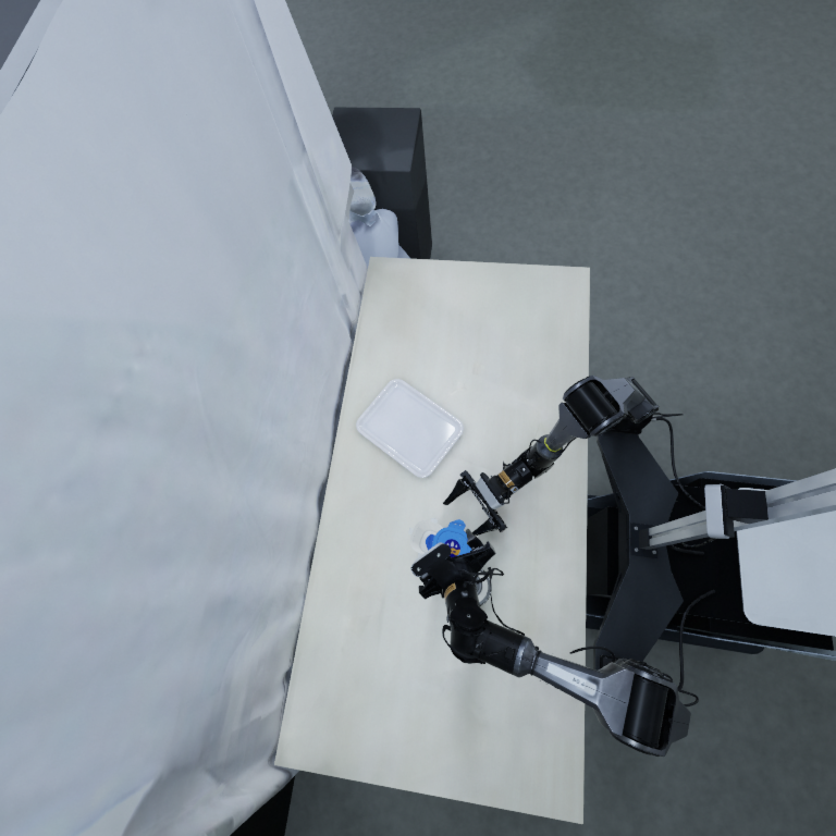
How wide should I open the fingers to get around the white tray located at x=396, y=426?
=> 0.26 m
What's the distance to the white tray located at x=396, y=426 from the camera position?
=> 1.27 m
